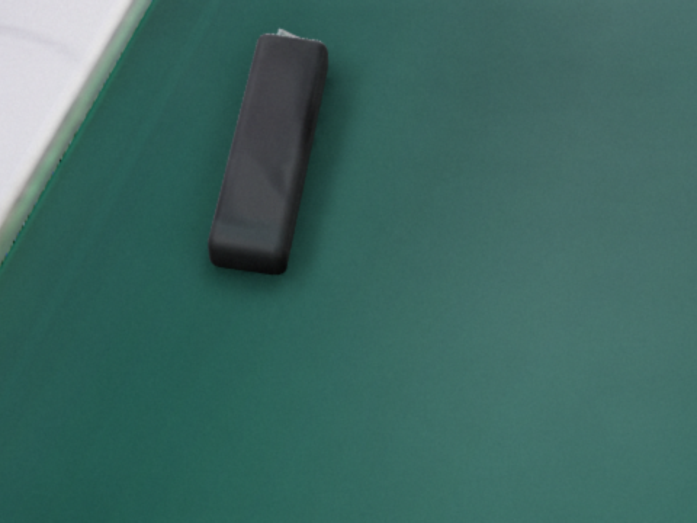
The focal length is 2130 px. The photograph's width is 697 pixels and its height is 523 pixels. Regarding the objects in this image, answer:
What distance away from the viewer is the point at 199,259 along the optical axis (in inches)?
24.47

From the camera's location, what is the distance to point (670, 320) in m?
0.615

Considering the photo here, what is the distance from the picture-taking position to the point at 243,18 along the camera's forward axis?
712mm

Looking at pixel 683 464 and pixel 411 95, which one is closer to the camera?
pixel 683 464

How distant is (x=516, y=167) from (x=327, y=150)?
0.059m

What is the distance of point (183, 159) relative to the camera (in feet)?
2.149

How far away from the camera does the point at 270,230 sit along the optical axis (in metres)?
0.617

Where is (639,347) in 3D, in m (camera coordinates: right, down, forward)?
(0.083, 0.025, 0.606)

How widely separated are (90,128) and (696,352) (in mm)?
200

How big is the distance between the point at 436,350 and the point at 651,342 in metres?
0.063

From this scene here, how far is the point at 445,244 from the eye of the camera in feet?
2.078

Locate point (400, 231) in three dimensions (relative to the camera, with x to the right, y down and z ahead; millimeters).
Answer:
(15, -9, 637)

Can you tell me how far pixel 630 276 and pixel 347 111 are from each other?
0.111 metres

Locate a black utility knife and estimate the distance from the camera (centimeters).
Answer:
[275,131], 64.8 centimeters

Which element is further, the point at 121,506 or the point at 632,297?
the point at 632,297

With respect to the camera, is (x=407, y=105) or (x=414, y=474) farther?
(x=407, y=105)

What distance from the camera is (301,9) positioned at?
2.356ft

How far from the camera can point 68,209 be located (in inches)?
24.95
